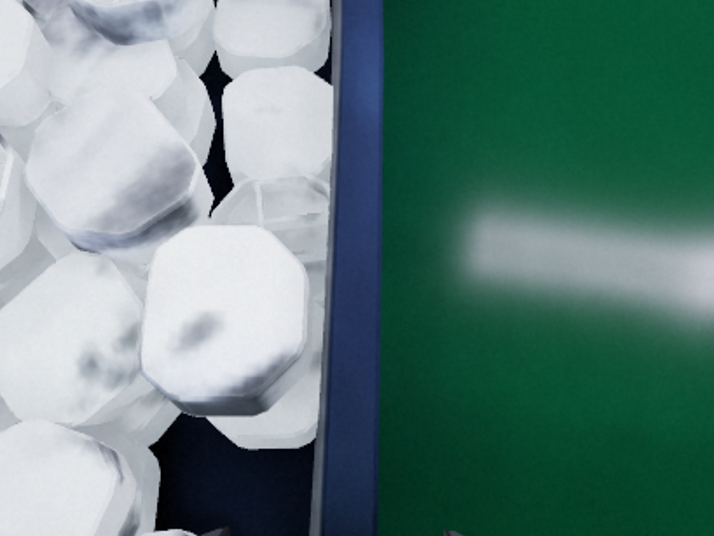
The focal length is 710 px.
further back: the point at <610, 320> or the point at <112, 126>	the point at <610, 320>
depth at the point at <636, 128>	10.3 inches
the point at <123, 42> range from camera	8.7 inches
